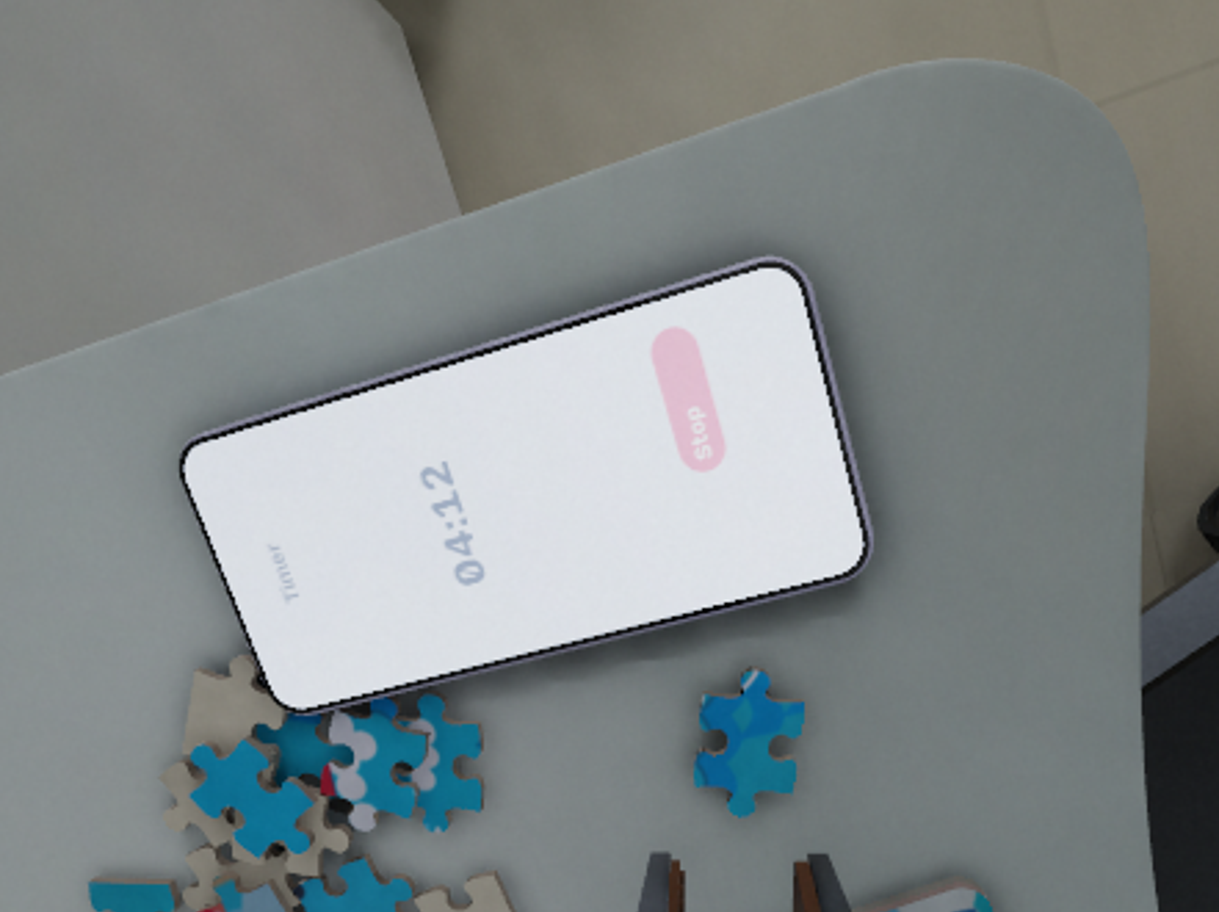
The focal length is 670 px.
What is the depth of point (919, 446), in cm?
16.9
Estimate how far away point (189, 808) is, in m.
0.202
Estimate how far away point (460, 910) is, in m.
0.201
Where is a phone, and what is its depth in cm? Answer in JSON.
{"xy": [606, 473], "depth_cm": 16.6}
